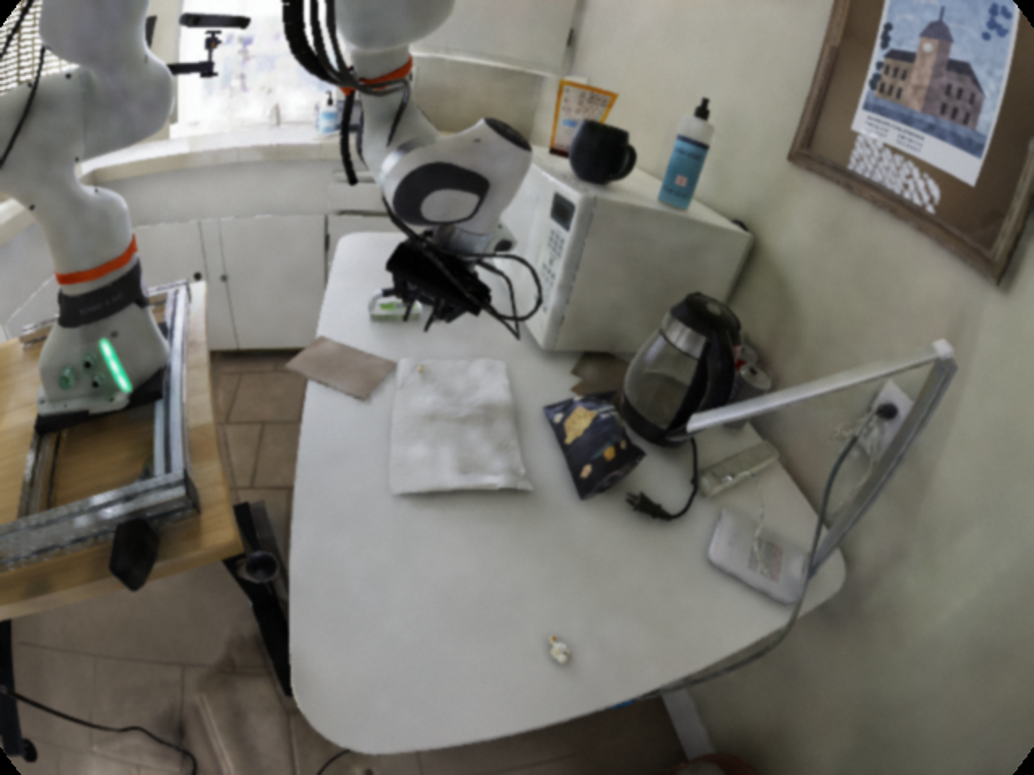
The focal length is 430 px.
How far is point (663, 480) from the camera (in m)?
0.615
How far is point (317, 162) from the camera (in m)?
1.291
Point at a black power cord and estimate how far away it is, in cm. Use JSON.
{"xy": [642, 506], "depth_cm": 54.8}
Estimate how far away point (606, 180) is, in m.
0.688
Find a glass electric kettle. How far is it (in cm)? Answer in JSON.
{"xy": [711, 349], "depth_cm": 54.9}
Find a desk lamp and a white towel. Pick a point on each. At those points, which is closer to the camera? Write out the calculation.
Desk lamp: at (908, 360), depth ~ 30.7 cm
White towel: at (451, 402), depth ~ 65.6 cm
Depths: 30.7 < 65.6
Closer: desk lamp
